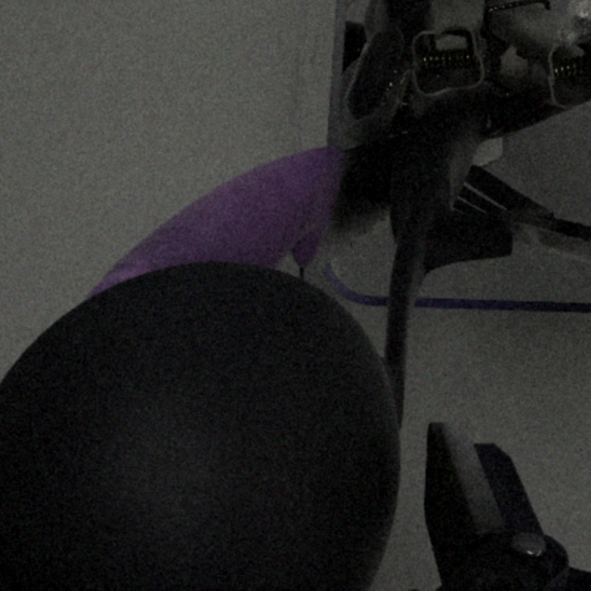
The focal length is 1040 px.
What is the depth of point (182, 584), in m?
0.16
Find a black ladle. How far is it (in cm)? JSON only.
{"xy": [89, 435], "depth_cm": 16.4}
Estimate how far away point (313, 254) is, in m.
0.28
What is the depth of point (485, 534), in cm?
16.2
